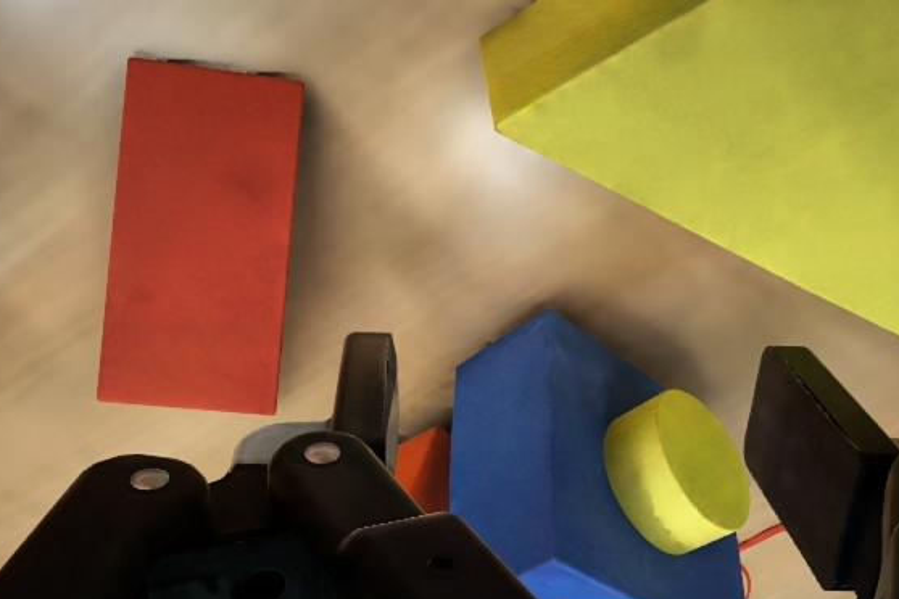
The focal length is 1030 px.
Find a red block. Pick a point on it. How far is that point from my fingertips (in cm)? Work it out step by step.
Where the fingertips would meet: at (570, 380), depth ≈ 17.0 cm
Red block: at (173, 173), depth ≈ 21.8 cm
Ahead = object depth − fingertip depth = 21.8 − 17.0 = 4.8 cm
Right of the fingertips ≈ -7.9 cm
Down from the fingertips ≈ -4.4 cm
Distance = √(ahead² + right² + down²) = √(4.8² + (-7.9)² + (-4.4)²) = 10.2 cm
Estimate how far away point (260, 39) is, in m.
0.218
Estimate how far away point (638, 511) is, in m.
0.248
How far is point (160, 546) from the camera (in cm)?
10.4
